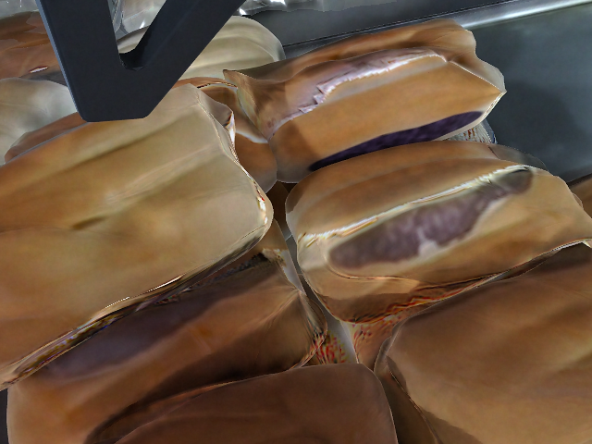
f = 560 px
(1) the depth at the filled bun at pixel (x=379, y=253)?
Solution: 183 millimeters
(2) Is the spot at pixel (x=85, y=260) or the spot at pixel (x=442, y=166) the nearer one?
Solution: the spot at pixel (x=85, y=260)
(3) What is the Euclidean distance between the filled bun at pixel (x=379, y=253) and the spot at pixel (x=442, y=166)?
Solution: 46 millimeters
(4) In three-dimensional space, how far apart are the spot at pixel (x=85, y=260) and the spot at pixel (x=240, y=200)?
Solution: 48 millimeters
(5) Depth to the spot at pixel (x=78, y=264), please.
Solution: 157 millimeters
